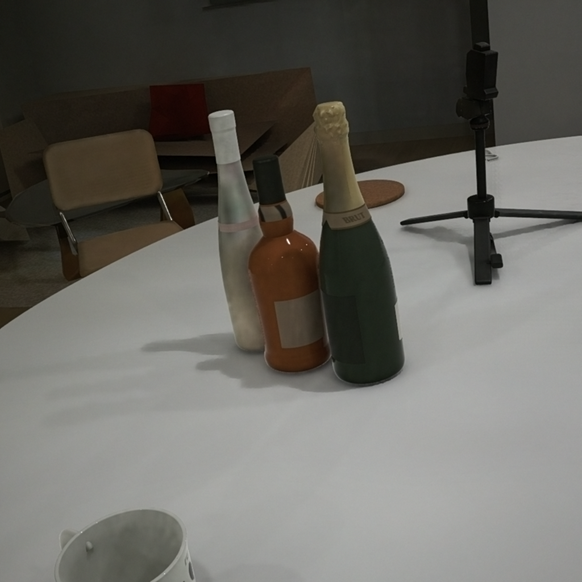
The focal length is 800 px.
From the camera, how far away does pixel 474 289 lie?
3.666 feet

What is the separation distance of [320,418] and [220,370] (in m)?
0.19

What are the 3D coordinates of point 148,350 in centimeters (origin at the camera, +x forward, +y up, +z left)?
(109.4, -8.2, 19.5)

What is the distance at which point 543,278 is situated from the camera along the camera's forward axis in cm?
111.8

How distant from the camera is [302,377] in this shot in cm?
95.7

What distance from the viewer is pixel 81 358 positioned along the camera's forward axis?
110.6cm

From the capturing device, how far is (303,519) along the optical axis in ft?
2.34

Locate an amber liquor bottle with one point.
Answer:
(299,302)

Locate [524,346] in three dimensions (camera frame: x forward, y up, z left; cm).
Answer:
(94.3, -6.6, -27.6)

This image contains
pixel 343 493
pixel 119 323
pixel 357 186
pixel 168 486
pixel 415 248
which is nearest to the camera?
pixel 343 493

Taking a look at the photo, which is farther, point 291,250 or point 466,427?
point 291,250

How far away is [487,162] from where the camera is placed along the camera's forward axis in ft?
5.65

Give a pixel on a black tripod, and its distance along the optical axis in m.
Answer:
[481, 53], 1.143 m

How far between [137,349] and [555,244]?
2.131 ft

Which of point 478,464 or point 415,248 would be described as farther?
point 415,248

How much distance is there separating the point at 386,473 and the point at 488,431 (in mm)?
118

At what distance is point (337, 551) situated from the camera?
26.28 inches

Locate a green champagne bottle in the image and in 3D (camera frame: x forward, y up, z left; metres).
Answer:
(364, 254), at (0.860, 0.040, -0.079)

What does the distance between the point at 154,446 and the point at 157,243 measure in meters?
0.74

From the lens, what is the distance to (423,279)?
46.45 inches
